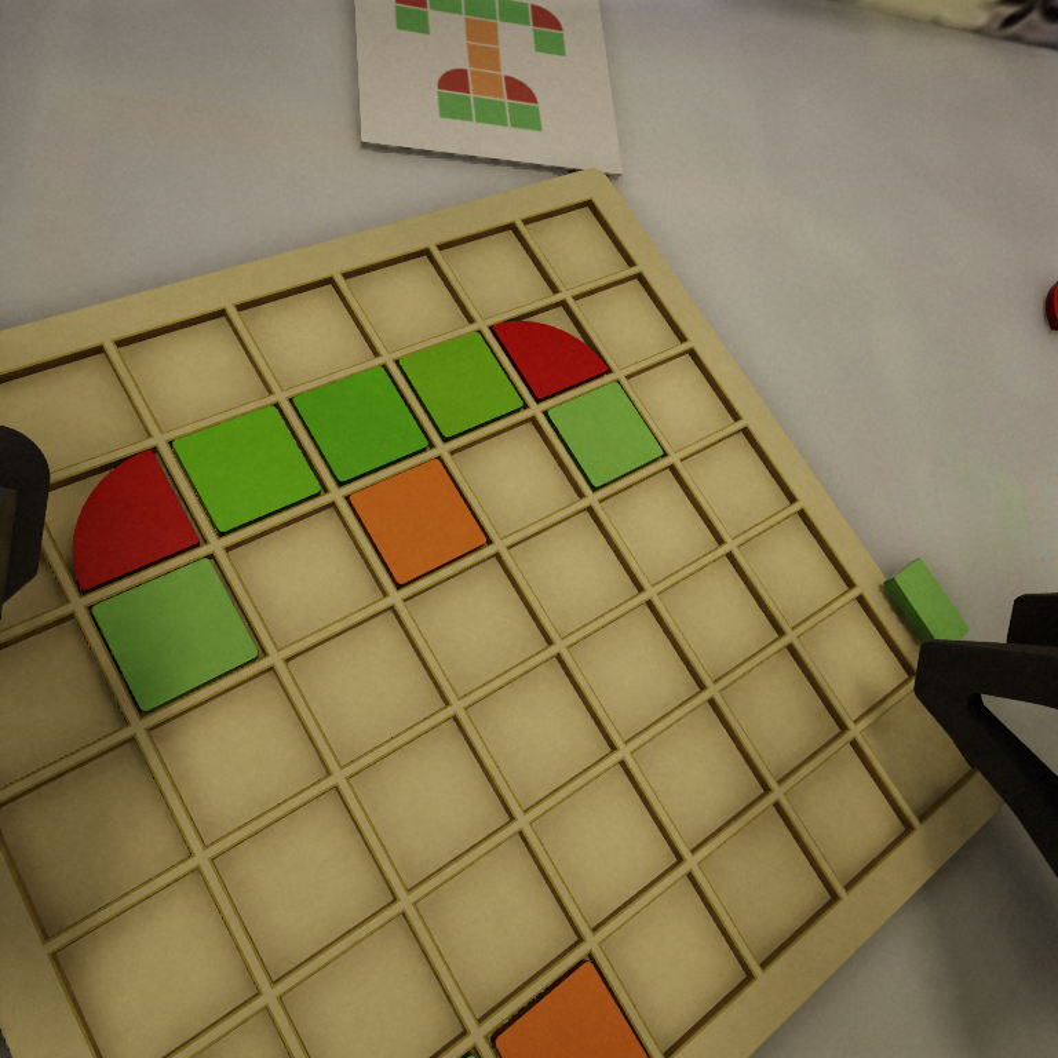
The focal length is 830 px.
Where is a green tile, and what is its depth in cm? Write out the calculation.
Pixel: (167, 616)
Edge pixels: (149, 581), (202, 687)
Size in pixels = √((202 - 149)² + (687 - 581)²) = 119 px
Physical size ≈ 2.5 cm
Depth = focal length · physical size / size in pixels = 830 · 2.5 / 119 = 17.4 cm
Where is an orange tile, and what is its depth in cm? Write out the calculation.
Pixel: (423, 507)
Edge pixels: (394, 475), (440, 568)
Size in pixels = √((440 - 394)² + (568 - 475)²) = 104 px
Physical size ≈ 2.6 cm
Depth = focal length · physical size / size in pixels = 830 · 2.6 / 104 = 20.8 cm
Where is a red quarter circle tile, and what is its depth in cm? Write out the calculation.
Pixel: (130, 507)
Edge pixels: (103, 478), (142, 570)
Size in pixels = √((142 - 103)² + (570 - 478)²) = 100 px
Physical size ≈ 2.3 cm
Depth = focal length · physical size / size in pixels = 830 · 2.3 / 100 = 19.1 cm
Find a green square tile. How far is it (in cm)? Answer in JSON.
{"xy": [911, 598], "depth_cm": 22.9}
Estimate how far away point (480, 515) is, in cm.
20.5
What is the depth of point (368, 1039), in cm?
16.0
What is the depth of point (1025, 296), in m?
0.317
